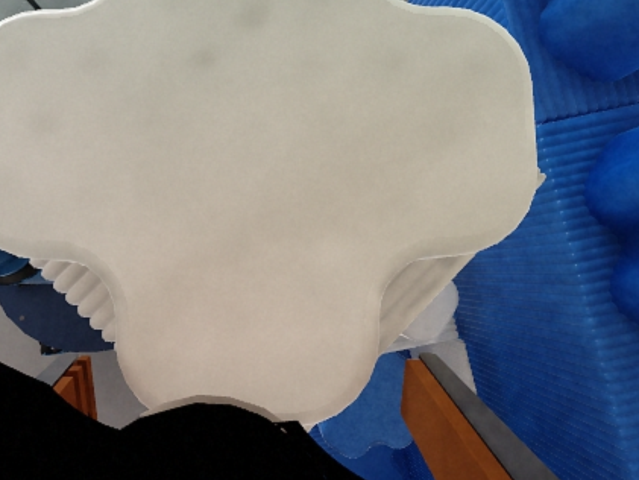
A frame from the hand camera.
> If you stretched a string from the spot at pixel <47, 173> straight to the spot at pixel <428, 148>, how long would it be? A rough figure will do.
Roughly 9 cm
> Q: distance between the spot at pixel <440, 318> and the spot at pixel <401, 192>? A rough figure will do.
Roughly 26 cm
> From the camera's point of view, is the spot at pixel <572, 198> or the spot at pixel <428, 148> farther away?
The spot at pixel <572, 198>
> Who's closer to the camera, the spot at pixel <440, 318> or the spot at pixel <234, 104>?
The spot at pixel <234, 104>
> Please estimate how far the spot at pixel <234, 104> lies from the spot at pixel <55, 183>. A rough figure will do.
Roughly 4 cm
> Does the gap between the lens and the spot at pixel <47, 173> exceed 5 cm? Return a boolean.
True
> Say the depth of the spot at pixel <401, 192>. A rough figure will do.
Roughly 9 cm
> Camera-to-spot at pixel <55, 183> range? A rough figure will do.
Roughly 8 cm
